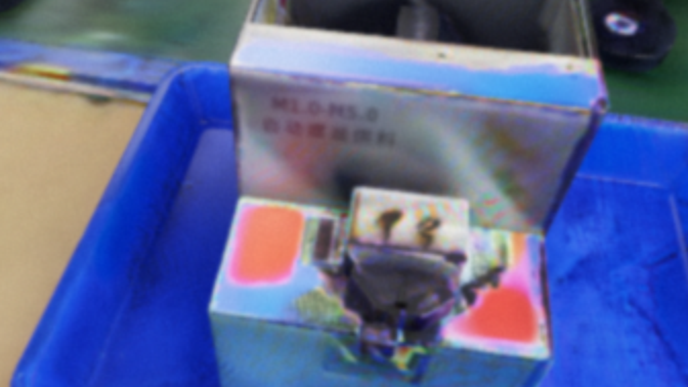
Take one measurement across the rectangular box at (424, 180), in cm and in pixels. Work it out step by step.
Real span ≈ 12.4 cm
Opposite edges: (235, 164), (566, 192)
Apparent span = √((566 − 235)² + (192 − 164)²) = 332 px
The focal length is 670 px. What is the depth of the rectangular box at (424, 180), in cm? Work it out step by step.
Depth = focal length × real span ÷ apparent span = 670 × 12.4 ÷ 332 = 25.0 cm
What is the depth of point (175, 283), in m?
0.358
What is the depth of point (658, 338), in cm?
33.6
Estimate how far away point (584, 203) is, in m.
0.392
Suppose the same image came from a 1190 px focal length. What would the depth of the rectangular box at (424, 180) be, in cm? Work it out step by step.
Depth = focal length × real span ÷ apparent span = 1190 × 12.4 ÷ 332 = 44.4 cm
